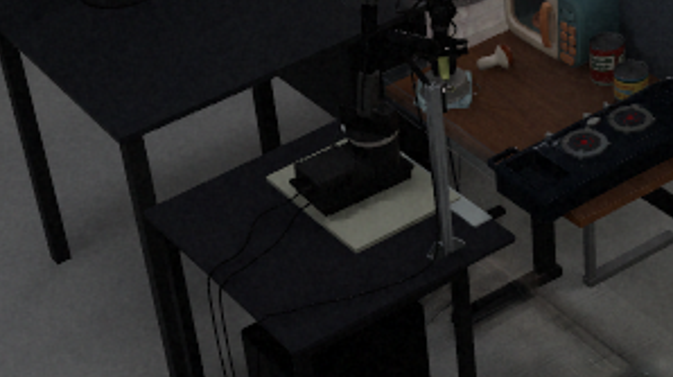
- Give me the depth of the dark blue toy stove @ (x=651, y=127). A rough figure will do.
- Approx. 3.3 meters
- I want to know how far the red tomato sauce can @ (x=606, y=57) is from the dark blue toy stove @ (x=651, y=127). A rough figure will do.
- Approx. 0.2 meters
- How far from pixel (x=366, y=114) is pixel (x=299, y=326)? A rough figure will do.
- Approx. 0.4 meters
